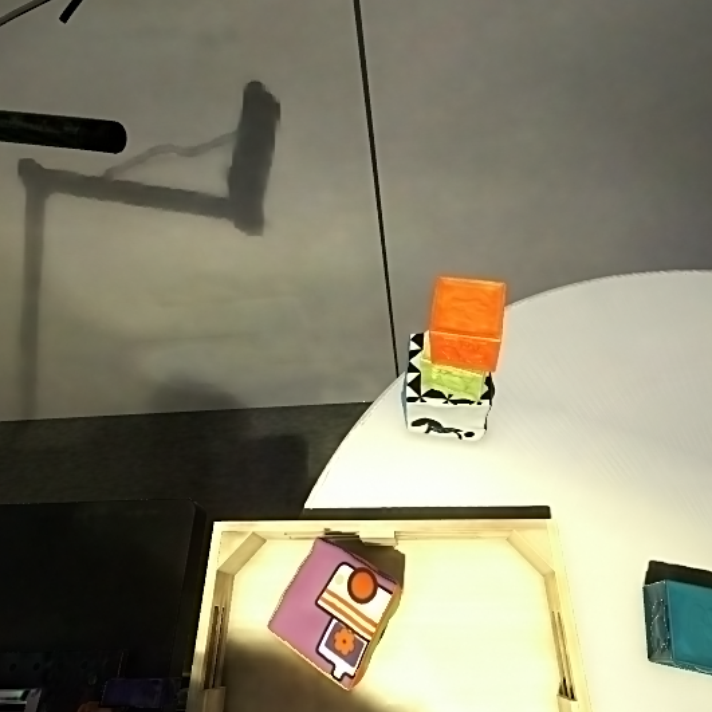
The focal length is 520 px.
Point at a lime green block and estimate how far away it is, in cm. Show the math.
Location: (436, 378)
Opposite edges: (419, 358), (485, 380)
Size in the image = sqrt((485 - 419)^2 + (380 - 358)^2) = 70 px
Real size: about 5.7 cm
Depth = focal length * real size / size in the image = 520 * 5.7 / 70 = 42.3 cm
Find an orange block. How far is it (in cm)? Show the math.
Location: (459, 309)
Opposite edges: (461, 367), (472, 279)
Size in the image = sqrt((472 - 461)^2 + (367 - 279)^2) = 89 px
Real size: about 7.5 cm
Depth = focal length * real size / size in the image = 520 * 7.5 / 89 = 43.8 cm
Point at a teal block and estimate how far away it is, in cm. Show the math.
Location: (679, 617)
Opposite edges: (692, 671), (707, 587)
Size in the image = sqrt((707 - 692)^2 + (671 - 587)^2) = 85 px
Real size: about 6.4 cm
Depth = focal length * real size / size in the image = 520 * 6.4 / 85 = 39.2 cm
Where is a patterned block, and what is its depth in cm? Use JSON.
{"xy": [439, 408], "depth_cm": 48.2}
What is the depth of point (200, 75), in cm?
72.6
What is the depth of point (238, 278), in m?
1.127
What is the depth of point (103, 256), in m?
1.062
